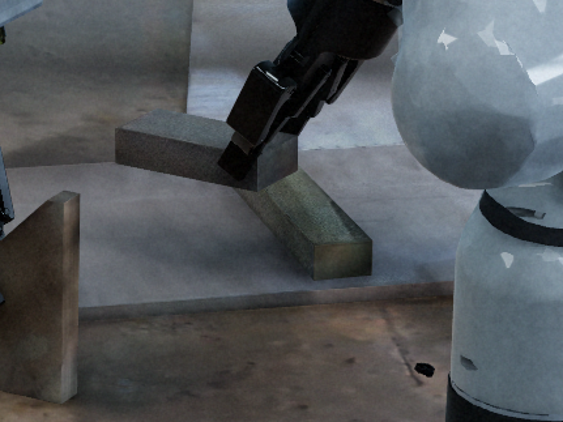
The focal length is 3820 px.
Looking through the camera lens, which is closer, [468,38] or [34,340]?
[468,38]

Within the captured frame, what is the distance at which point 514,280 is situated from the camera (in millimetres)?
2107

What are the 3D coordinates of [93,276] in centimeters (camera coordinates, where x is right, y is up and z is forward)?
(-13.2, -4.6, 268.2)

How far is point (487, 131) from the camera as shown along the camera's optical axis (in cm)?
200.0

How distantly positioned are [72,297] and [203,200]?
0.36 metres

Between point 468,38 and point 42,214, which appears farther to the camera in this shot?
point 42,214

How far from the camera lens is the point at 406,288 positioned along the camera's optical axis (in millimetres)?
2684

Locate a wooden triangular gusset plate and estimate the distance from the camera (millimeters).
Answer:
(21, 335), 2493 millimeters

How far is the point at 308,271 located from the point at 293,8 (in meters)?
0.22

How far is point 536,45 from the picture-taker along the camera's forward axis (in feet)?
6.58

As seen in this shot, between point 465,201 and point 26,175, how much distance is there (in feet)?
1.08

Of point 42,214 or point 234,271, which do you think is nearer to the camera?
point 42,214

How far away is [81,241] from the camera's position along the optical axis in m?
2.75

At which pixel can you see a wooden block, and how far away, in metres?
[316,247], 2.676 metres

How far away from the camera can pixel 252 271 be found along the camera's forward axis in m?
2.70

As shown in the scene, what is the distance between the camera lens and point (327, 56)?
2.58m

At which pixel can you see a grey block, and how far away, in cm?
(173, 133), 266.3 cm

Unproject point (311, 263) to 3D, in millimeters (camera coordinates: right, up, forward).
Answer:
(21, -37, 2684)

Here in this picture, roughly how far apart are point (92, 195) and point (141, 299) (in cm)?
20.9

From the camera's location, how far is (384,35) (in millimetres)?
2563
